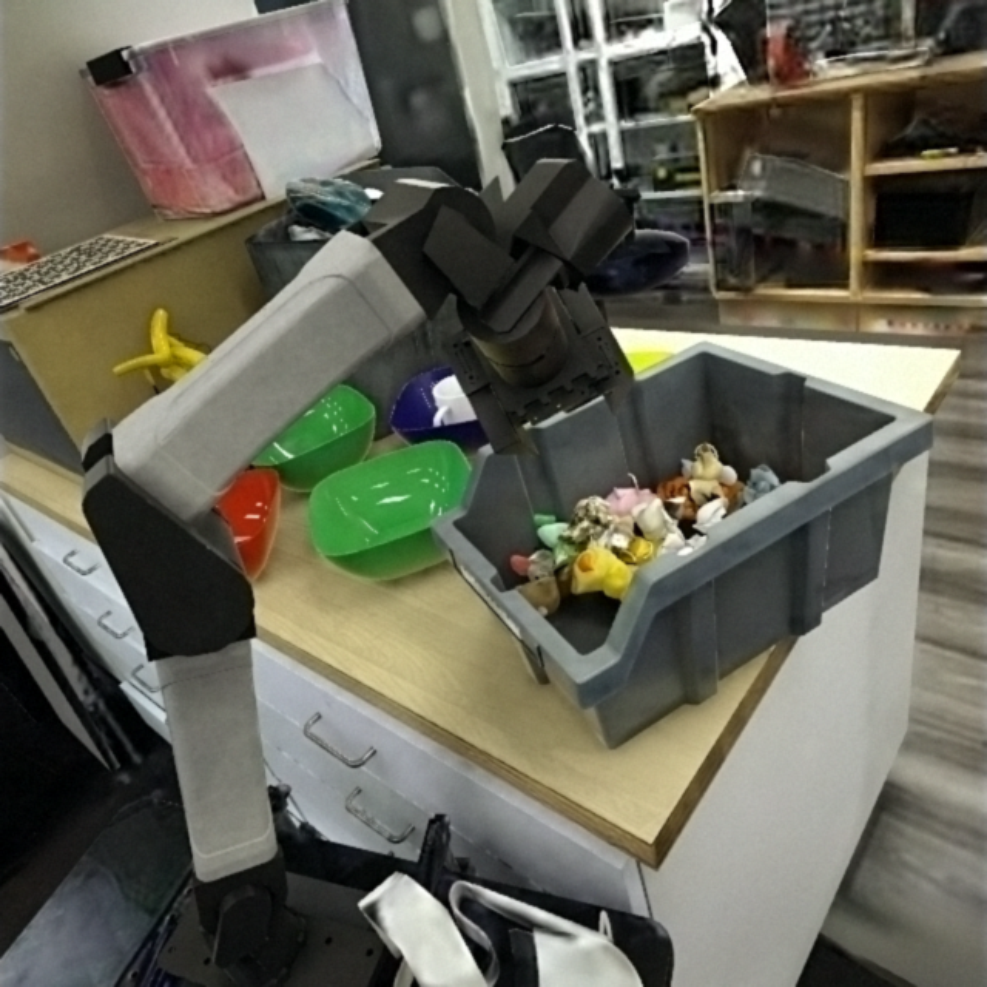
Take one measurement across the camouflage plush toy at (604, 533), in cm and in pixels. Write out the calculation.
Actual size: about 6.5 cm
Edge pixels: (572, 515), (628, 547)
Apparent size = sqrt((628 - 572)^2 + (547 - 515)^2) = 64 px
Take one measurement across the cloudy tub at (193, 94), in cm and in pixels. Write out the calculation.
Actual size: about 46.6 cm
Edge pixels: (119, 144), (366, 85)
Apparent size = sqrt((366 - 119)^2 + (144 - 85)^2) = 254 px
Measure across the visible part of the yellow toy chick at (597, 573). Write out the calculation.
Actual size: about 4.2 cm
Edge pixels: (595, 590), (602, 547)
Apparent size = sqrt((602 - 595)^2 + (590 - 547)^2) = 44 px
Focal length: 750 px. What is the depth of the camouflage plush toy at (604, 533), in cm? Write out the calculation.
Depth = focal length * actual size / apparent size = 750 * 6.5 / 64 = 76.2 cm
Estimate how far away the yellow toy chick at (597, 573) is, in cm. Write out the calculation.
Depth = focal length * actual size / apparent size = 750 * 4.2 / 44 = 71.6 cm
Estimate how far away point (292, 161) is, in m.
1.374
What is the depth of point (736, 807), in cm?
76.5
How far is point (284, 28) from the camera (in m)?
1.307
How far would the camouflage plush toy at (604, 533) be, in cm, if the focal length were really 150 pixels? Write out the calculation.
Depth = focal length * actual size / apparent size = 150 * 6.5 / 64 = 15.2 cm
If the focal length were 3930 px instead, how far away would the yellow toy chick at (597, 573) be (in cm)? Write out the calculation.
Depth = focal length * actual size / apparent size = 3930 * 4.2 / 44 = 375.1 cm
